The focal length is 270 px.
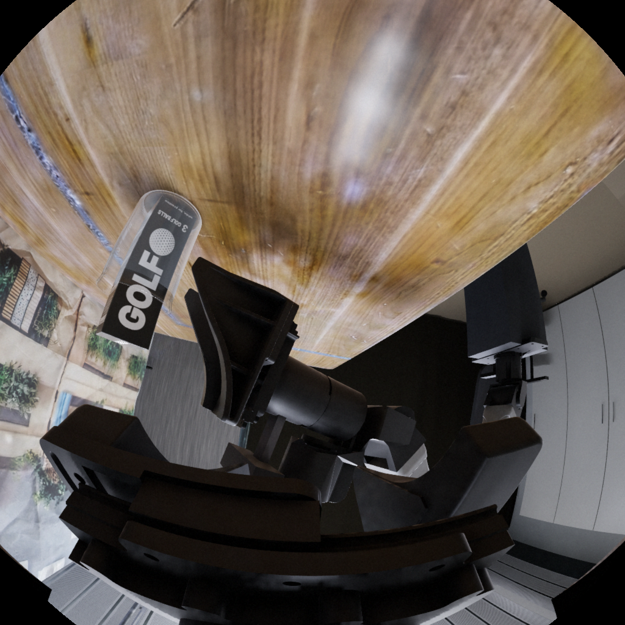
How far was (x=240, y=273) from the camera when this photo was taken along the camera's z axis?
33.6 cm

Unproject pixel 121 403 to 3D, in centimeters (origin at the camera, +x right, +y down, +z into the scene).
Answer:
(-69.2, 33.1, 77.1)

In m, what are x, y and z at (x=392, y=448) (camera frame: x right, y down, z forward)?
(0.083, 0.142, 0.249)

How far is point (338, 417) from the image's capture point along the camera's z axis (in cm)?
23.6

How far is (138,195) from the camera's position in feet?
0.670

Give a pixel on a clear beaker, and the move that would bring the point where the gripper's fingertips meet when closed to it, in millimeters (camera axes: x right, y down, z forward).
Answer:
[174, 229], offset (-108, -162, 57)

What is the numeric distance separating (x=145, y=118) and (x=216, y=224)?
0.128 m

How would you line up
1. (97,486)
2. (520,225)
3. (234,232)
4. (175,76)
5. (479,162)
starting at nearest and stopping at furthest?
1. (97,486)
2. (175,76)
3. (479,162)
4. (520,225)
5. (234,232)

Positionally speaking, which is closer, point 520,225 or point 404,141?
point 404,141

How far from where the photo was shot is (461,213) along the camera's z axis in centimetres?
17.8

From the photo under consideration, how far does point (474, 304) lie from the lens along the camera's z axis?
0.559 meters

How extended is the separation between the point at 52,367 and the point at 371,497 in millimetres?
704

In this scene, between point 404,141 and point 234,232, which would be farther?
point 234,232

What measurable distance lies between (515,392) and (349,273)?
16.94 inches

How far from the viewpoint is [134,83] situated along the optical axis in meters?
0.099

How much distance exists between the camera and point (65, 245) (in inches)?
12.04

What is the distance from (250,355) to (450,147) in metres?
0.195

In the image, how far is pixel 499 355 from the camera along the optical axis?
19.16 inches
